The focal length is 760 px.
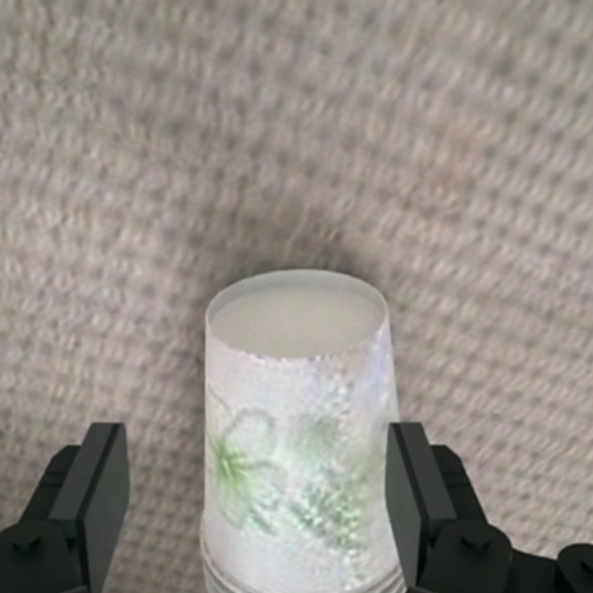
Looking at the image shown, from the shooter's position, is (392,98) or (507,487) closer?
(392,98)

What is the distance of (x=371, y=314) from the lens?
0.22m

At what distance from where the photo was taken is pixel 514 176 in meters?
0.23

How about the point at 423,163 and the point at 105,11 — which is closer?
the point at 105,11

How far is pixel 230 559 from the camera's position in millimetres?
231

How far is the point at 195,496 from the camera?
0.30 meters

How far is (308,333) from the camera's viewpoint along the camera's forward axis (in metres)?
0.21

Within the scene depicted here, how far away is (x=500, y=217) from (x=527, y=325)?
44mm

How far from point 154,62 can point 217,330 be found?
2.99 inches

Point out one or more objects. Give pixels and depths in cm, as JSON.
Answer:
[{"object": "white cups", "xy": [284, 448], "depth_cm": 20.6}]

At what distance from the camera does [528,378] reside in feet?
0.89

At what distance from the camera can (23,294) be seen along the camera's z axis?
0.801 ft

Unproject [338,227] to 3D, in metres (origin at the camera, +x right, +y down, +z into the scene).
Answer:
(0.013, -0.021, 0.233)

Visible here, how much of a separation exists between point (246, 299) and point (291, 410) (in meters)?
0.05

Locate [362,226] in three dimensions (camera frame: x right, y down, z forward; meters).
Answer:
(0.020, -0.021, 0.233)

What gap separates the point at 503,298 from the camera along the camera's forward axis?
0.25 metres

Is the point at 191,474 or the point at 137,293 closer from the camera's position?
the point at 137,293

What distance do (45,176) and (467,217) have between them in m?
0.13
